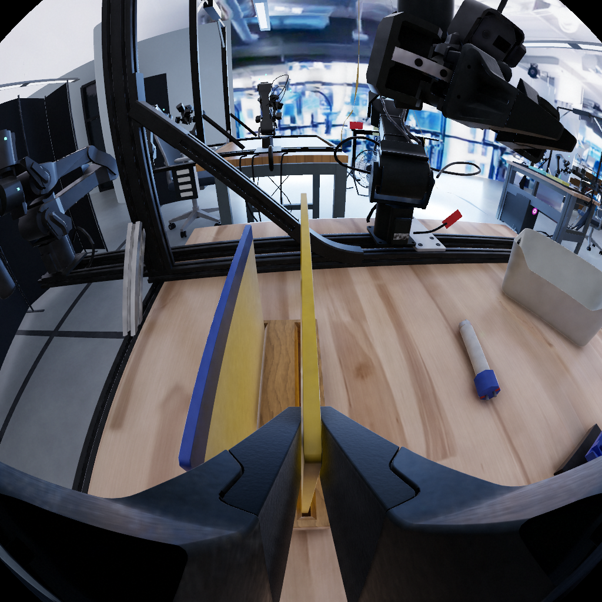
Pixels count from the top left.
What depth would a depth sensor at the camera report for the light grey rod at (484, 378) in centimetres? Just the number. 21
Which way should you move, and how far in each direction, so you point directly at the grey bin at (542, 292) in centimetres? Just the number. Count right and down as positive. (+33, -4)
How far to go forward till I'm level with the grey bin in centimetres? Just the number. 20
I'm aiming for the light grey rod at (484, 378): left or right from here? right
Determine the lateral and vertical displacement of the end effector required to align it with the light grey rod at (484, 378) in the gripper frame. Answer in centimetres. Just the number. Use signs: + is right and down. (+17, +4)
